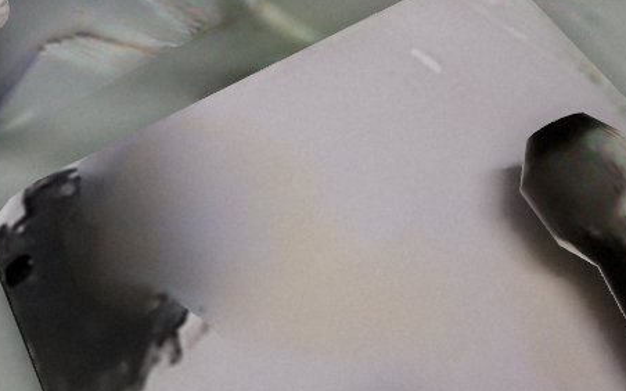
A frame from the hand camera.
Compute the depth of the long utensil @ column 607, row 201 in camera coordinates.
~12.0 centimetres

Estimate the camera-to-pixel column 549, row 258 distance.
~13.7 centimetres

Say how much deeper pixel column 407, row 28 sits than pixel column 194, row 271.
~3.3 centimetres

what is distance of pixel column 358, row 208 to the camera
~13.8 centimetres

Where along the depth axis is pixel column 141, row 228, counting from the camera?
~13.1 centimetres

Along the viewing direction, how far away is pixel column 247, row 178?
~13.8 centimetres

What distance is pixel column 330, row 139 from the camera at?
~14.5 centimetres

